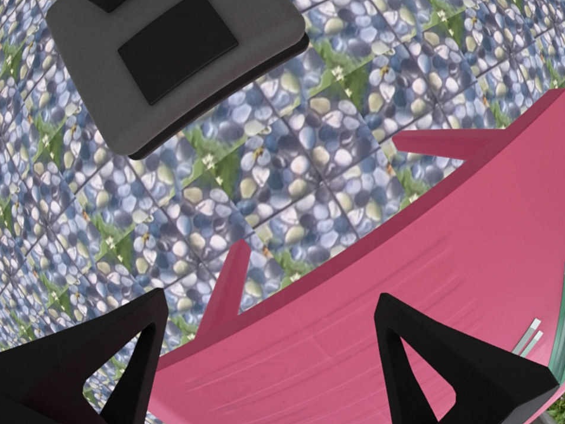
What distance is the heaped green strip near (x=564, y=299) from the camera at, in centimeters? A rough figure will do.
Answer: around 24 cm
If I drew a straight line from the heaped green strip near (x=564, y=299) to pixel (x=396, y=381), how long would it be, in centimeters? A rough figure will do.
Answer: around 38 cm
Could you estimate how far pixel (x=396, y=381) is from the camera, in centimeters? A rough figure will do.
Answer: around 9 cm
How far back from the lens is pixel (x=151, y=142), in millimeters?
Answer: around 574 mm
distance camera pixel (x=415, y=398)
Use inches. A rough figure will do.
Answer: around 3 in
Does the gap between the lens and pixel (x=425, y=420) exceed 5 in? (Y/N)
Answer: N
